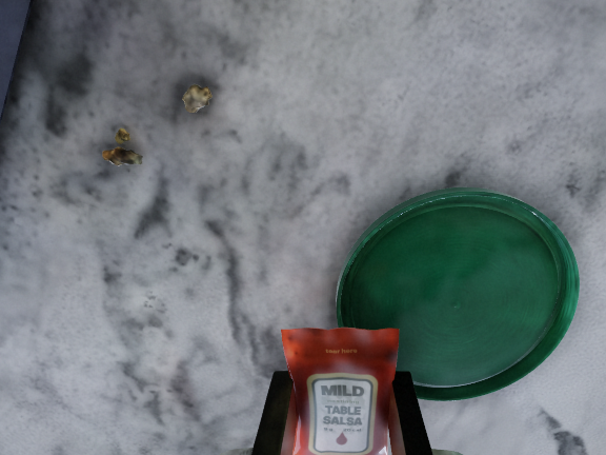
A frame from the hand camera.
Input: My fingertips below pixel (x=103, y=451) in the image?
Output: No
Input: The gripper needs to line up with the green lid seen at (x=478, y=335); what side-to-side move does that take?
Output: 52 mm to the right
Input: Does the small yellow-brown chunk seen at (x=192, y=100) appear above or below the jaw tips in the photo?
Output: Above
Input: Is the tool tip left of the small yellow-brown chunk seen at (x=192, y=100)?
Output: No
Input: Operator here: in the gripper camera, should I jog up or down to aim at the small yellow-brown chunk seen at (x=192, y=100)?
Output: Up
